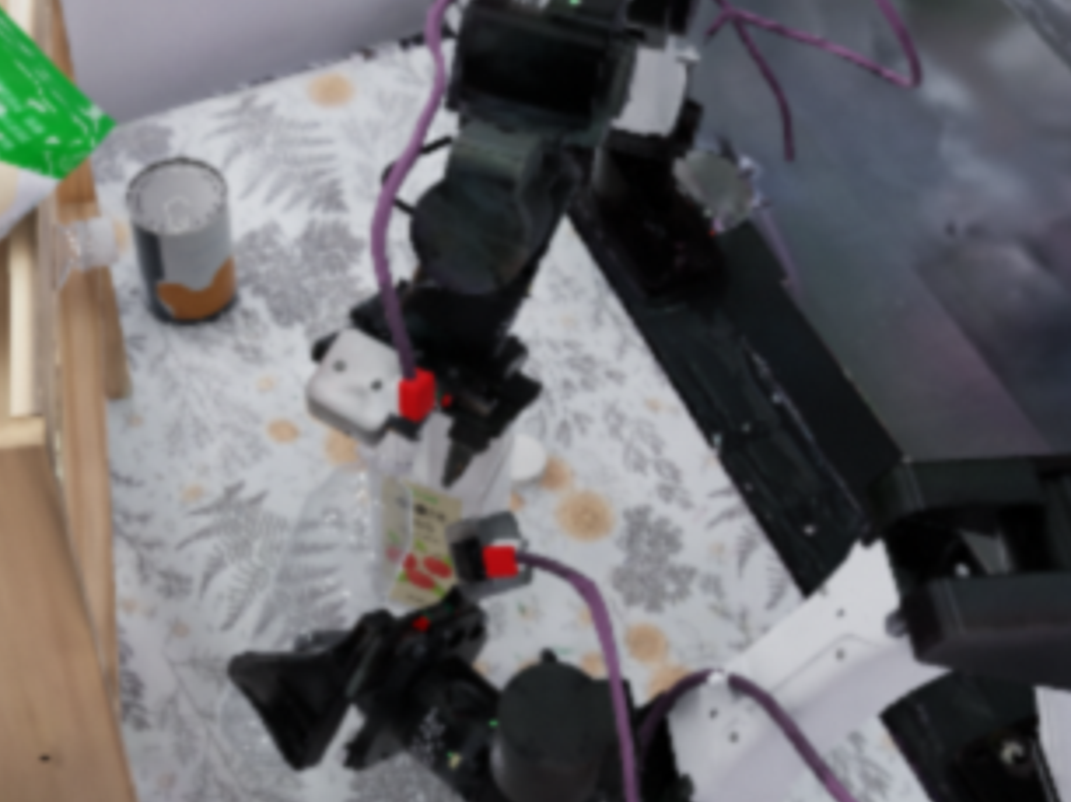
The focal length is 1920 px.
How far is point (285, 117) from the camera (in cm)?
159.7
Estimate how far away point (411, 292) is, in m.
0.973
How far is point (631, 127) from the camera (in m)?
1.378
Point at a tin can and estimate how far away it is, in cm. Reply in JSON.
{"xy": [173, 285], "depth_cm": 141.0}
